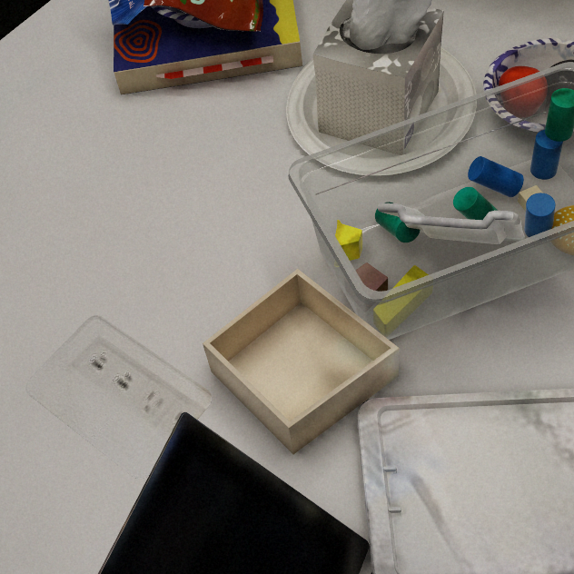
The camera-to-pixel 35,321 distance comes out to 110.2 centimeters.
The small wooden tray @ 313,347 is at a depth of 105.2 centimeters.
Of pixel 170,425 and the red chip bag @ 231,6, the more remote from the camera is the red chip bag @ 231,6.
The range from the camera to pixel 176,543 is 81.1 centimeters.
